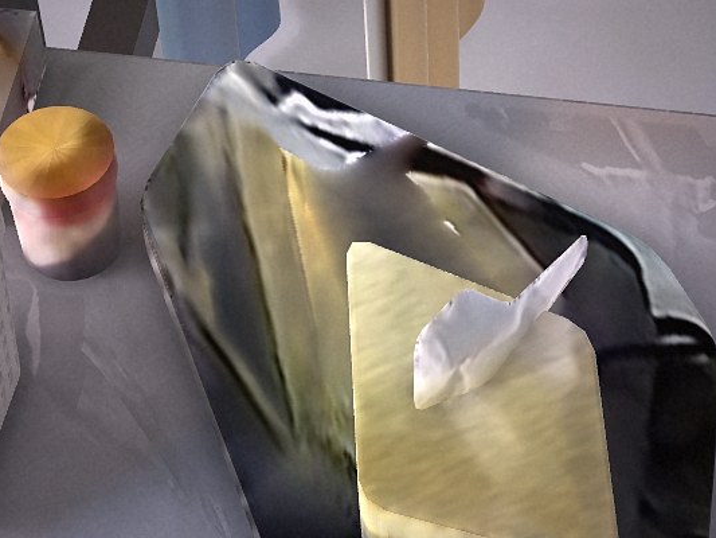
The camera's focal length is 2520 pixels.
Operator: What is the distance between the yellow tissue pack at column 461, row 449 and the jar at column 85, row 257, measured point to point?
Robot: I'd say 24.0 cm.
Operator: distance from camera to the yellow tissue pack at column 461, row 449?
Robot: About 105.8 cm.
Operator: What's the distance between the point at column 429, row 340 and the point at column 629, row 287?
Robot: Around 16.2 cm, point to point.
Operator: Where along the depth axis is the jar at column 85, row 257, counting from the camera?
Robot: It's 120.3 cm away.
